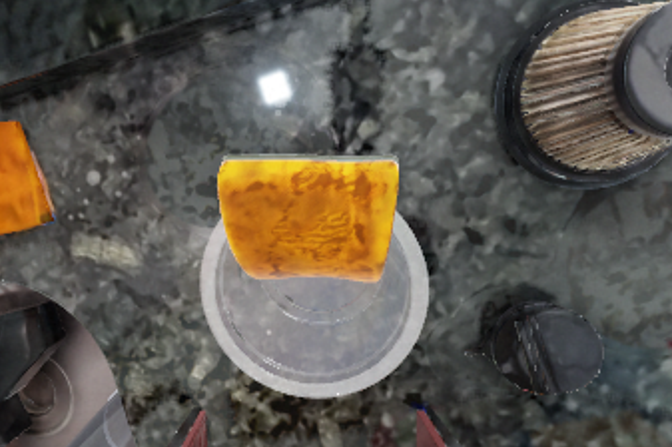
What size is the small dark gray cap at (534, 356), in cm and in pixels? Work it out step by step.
True size ≈ 5.1 cm
Endpoints: (516, 386), (565, 307)
Size in the image = √((565 − 516)² + (386 − 307)²) = 93 px
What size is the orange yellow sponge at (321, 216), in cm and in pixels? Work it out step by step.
True size ≈ 7.5 cm
Endpoints: (221, 215), (394, 218)
Size in the image = √((394 − 221)² + (218 − 215)²) = 173 px
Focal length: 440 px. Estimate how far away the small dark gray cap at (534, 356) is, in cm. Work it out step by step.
Depth = focal length × true size / size in the image = 440 × 5.1 / 93 = 24.1 cm
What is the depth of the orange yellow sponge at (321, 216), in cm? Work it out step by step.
Depth = focal length × true size / size in the image = 440 × 7.5 / 173 = 19.1 cm
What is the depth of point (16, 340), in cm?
44.9
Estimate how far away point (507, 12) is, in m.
0.229
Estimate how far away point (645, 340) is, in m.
0.242
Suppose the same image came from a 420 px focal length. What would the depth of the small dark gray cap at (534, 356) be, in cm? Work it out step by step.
Depth = focal length × true size / size in the image = 420 × 5.1 / 93 = 23.0 cm
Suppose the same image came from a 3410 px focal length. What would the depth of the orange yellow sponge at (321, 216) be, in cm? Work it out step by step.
Depth = focal length × true size / size in the image = 3410 × 7.5 / 173 = 147.8 cm
